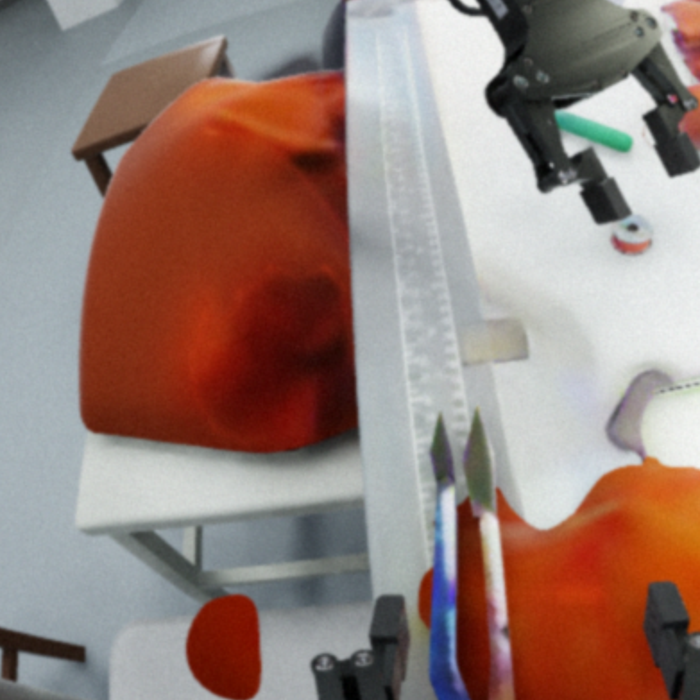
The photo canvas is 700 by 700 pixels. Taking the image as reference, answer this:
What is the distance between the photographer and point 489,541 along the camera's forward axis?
0.21 meters

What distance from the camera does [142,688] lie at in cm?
71.1

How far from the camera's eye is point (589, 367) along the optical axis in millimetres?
254

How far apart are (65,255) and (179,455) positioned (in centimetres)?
133.4

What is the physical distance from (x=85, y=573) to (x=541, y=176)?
1182mm

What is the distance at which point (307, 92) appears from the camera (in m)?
0.72

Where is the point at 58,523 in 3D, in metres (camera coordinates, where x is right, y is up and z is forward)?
(-0.631, -0.351, 1.208)

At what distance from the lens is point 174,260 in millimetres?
671

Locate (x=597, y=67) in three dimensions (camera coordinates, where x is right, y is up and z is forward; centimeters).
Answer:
(9.8, 12.1, 23.0)

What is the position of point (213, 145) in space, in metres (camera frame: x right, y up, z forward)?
(-0.162, 0.231, 0.689)

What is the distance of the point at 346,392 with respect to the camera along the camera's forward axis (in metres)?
0.59

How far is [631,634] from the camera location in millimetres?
175

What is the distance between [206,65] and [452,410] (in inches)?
46.32

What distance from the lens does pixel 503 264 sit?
0.984ft

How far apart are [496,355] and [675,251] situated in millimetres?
108

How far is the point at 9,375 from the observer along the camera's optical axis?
59.88 inches

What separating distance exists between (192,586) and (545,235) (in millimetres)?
737

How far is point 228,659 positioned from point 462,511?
12.0 centimetres
